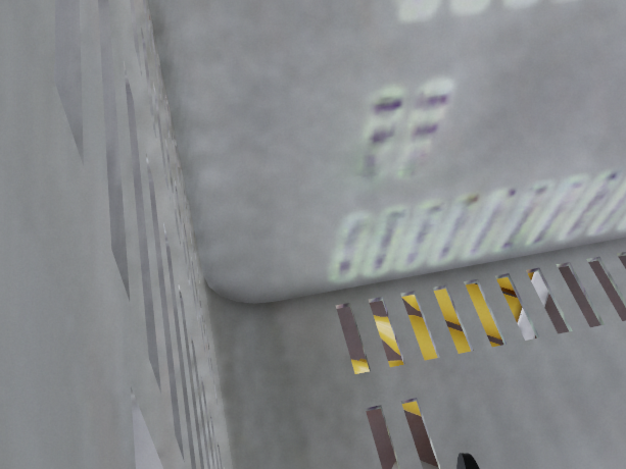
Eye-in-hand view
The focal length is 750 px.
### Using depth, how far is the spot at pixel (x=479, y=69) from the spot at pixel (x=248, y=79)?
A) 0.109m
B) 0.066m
A)

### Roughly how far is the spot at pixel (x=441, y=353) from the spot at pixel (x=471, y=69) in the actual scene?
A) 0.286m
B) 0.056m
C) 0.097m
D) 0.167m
D)

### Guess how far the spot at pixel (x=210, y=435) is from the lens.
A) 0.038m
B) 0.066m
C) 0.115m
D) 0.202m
D)

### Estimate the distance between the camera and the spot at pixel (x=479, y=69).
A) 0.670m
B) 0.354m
B)

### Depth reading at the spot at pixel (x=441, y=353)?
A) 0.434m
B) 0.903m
A)

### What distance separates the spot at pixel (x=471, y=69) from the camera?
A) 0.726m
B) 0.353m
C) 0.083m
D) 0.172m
B)

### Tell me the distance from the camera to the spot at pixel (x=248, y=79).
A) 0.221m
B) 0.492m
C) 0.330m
C)

